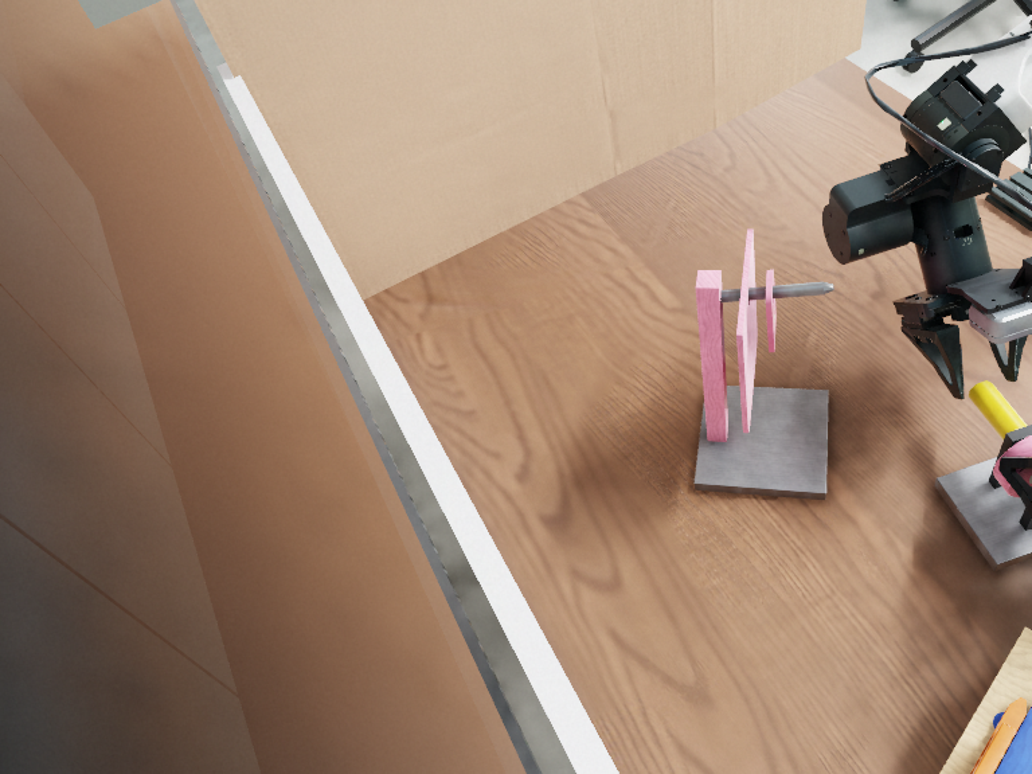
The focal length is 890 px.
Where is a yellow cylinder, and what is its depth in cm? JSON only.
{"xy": [997, 409], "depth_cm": 81.4}
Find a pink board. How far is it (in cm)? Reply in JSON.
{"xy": [747, 327], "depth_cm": 77.9}
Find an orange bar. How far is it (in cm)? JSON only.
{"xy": [1017, 712], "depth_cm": 65.9}
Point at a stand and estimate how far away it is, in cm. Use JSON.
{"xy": [746, 465], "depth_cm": 92.3}
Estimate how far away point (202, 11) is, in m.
0.879
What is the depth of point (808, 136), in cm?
123.6
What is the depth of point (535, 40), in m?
1.064
